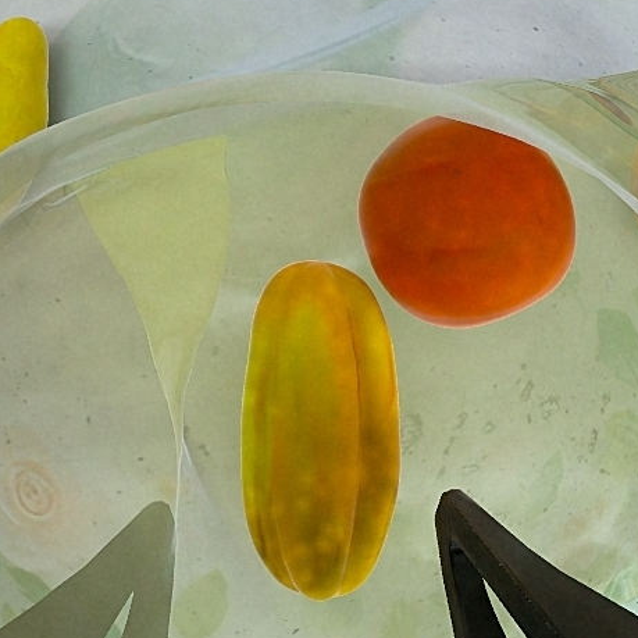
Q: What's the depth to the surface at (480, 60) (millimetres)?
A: 159 mm
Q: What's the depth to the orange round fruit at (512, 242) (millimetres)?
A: 88 mm
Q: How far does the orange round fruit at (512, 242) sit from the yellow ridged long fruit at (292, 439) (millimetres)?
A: 75 mm
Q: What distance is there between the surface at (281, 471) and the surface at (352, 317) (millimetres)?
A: 49 mm
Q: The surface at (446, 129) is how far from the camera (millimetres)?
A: 98 mm
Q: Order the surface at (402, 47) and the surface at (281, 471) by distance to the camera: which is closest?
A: the surface at (281, 471)
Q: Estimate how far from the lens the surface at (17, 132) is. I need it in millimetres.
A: 116 mm
